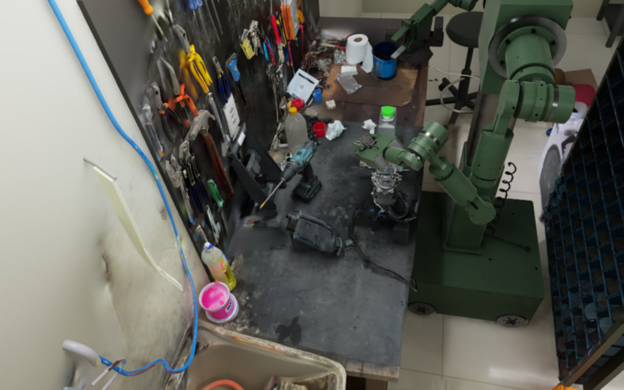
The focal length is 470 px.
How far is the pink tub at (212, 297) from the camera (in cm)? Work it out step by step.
Physical span: about 12.4 cm
Edge pixels: (206, 285), (229, 319)
Span in the image = sqrt((229 - 206)^2 + (319 - 285)^2) = 41 px
Distance from the camera = focal length * physical span / span in the image = 470 * 12.4 / 41 = 142.1 cm
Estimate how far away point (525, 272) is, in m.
2.084
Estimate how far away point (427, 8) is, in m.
1.761
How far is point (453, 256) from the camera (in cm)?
216.5
